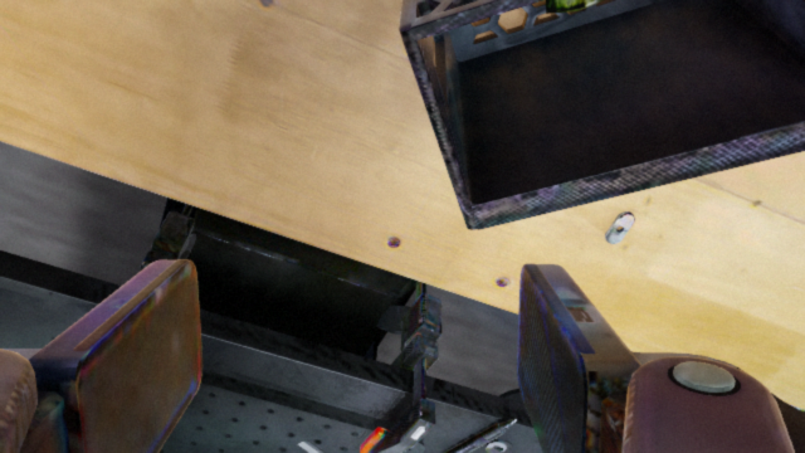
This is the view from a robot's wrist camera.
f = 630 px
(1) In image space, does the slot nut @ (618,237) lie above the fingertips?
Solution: yes
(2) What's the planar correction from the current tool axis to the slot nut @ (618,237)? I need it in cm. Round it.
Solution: right: 14, then down: 6
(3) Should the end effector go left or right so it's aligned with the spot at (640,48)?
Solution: right
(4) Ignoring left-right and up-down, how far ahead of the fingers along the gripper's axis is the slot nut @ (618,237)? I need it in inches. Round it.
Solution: 11
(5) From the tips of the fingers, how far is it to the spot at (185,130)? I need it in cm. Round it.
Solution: 29
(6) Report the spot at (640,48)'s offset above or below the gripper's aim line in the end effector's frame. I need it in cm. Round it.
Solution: up: 5
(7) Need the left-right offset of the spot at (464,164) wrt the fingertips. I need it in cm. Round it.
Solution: right: 3
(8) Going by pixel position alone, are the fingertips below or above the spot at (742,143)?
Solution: below
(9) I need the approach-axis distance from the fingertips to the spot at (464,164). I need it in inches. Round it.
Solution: 5
